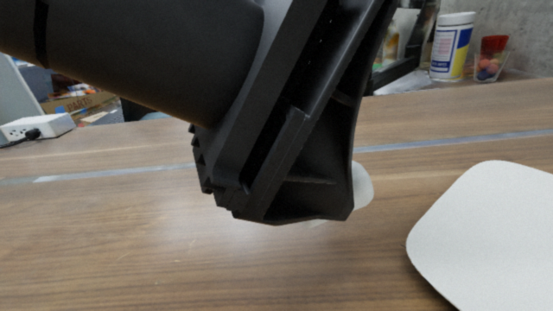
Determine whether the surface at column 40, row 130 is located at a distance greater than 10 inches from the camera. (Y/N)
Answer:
Y
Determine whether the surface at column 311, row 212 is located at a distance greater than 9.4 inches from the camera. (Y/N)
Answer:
N
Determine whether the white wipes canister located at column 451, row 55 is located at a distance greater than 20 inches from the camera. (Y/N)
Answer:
Y
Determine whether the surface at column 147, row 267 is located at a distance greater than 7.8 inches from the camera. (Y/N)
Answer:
Y
